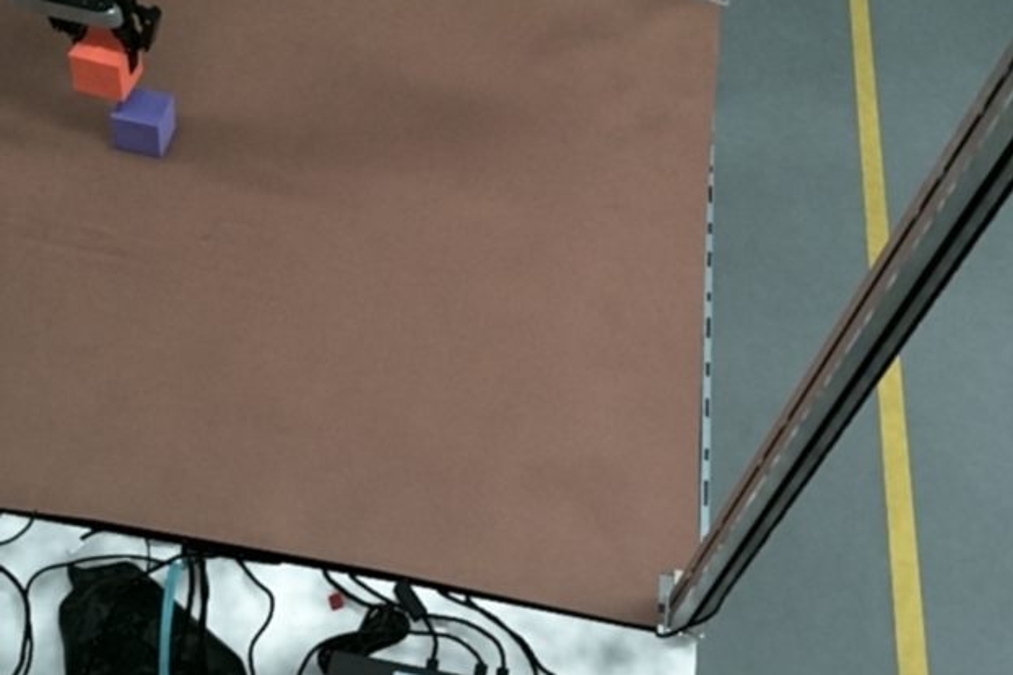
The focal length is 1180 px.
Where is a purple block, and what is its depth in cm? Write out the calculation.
Location: (134, 129)
Endpoints: (136, 154), (149, 89)
Span in pixels = sqrt((149 - 136)^2 + (154 - 89)^2) = 66 px
True span ≈ 8.6 cm
Distance = focal length * true span / span in pixels = 1180 * 8.6 / 66 = 153.8 cm
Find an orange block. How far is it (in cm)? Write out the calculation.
Location: (98, 52)
Endpoints: (74, 47), (133, 86)
Span in pixels = sqrt((133 - 74)^2 + (86 - 47)^2) = 71 px
True span ≈ 8.3 cm
Distance = focal length * true span / span in pixels = 1180 * 8.3 / 71 = 137.9 cm
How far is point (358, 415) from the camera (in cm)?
136.1
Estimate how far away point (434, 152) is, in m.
1.66
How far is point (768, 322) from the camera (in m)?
2.61
